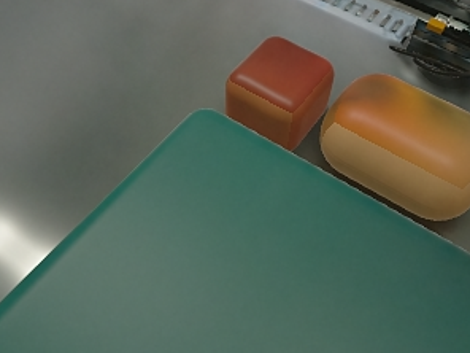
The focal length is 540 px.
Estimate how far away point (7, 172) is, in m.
0.34
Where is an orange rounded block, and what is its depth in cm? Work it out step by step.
Position in the image: (410, 124)
Edge pixels: (382, 195), (432, 95)
Size in the image = sqrt((432 - 382)^2 + (195 - 95)^2) = 112 px
Real size: about 6.6 cm
Depth = focal length * real size / size in the image = 540 * 6.6 / 112 = 31.8 cm
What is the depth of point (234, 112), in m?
0.34
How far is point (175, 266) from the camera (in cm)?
17.0
